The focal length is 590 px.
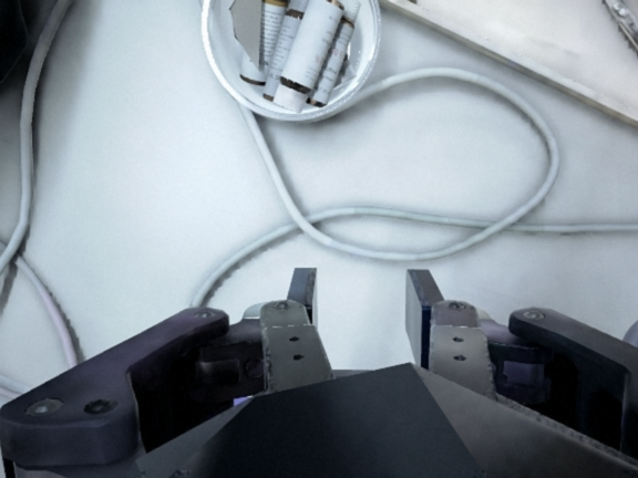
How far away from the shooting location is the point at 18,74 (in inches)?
18.41

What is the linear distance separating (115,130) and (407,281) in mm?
350

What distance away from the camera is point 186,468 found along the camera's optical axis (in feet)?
0.220

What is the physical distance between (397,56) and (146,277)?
26.7 centimetres

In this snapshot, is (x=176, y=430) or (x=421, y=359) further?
(x=421, y=359)

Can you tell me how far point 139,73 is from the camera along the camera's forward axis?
1.527ft

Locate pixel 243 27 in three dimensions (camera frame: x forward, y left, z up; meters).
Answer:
(0.410, 0.052, 0.146)

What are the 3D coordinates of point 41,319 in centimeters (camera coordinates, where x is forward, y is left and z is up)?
(49.6, 22.8, -6.6)

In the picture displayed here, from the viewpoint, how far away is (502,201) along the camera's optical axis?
1.553 ft

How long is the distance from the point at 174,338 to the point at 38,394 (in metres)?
0.031

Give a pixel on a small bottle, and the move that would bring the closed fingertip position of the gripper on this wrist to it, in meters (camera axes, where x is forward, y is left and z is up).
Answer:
(307, 59), offset (0.197, 0.022, 0.140)

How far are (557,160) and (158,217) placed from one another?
31.6 cm

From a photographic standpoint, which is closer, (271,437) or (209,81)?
(271,437)

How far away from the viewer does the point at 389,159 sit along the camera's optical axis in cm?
47.1

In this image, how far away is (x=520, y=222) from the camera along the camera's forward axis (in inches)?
18.56

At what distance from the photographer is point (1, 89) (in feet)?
1.540

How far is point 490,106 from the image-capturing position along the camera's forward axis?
46.3 cm

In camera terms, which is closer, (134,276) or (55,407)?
(55,407)
